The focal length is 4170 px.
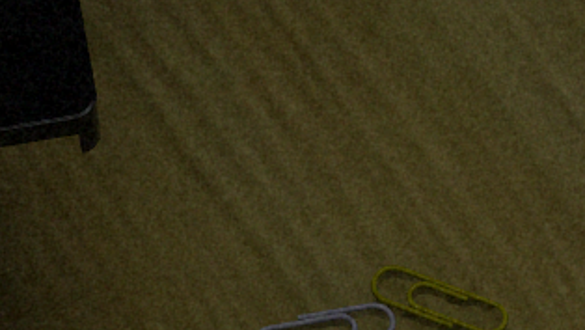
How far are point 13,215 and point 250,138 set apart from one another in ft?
0.165

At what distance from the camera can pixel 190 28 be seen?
0.857 meters

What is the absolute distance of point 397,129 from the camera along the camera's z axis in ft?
2.766

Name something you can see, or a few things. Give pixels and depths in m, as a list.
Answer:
- yellow paper clip [446, 323]: 0.818 m

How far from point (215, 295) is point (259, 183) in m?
0.027

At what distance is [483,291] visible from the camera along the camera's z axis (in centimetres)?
82.4

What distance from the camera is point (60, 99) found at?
730 mm

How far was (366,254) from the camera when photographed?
82.9 centimetres

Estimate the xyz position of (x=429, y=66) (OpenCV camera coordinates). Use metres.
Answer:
(0.028, -0.020, 0.850)

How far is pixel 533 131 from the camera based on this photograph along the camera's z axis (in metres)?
0.842

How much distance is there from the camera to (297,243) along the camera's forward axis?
0.831 meters

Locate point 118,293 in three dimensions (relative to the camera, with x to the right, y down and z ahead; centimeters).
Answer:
(-3.5, 2.6, 82.7)

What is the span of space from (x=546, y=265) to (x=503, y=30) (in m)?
0.056

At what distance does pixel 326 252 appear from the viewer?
830mm
